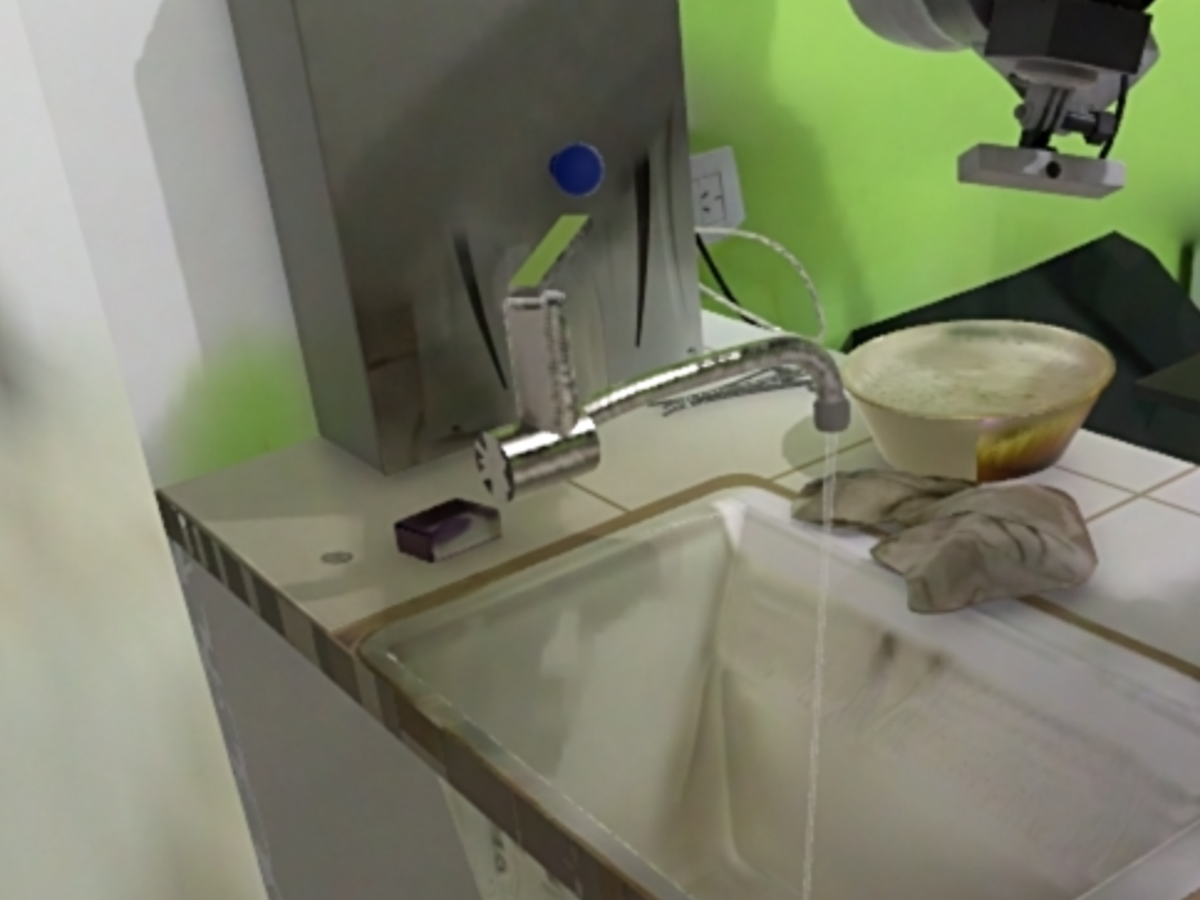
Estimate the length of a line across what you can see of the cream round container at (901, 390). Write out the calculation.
Actual span ≈ 16.6 cm
Edge pixels: (852, 401), (1095, 401)
Span in the image = 1095 - 852 = 243 px
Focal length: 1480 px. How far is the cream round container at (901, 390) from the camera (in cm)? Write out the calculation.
Distance from the camera = focal length * actual span / span in the image = 1480 * 16.6 / 243 = 101.1 cm
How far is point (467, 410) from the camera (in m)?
1.20
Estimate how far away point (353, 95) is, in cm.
105.3
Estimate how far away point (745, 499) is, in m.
1.08
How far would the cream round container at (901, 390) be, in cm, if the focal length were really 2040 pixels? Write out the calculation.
Distance from the camera = focal length * actual span / span in the image = 2040 * 16.6 / 243 = 139.4 cm
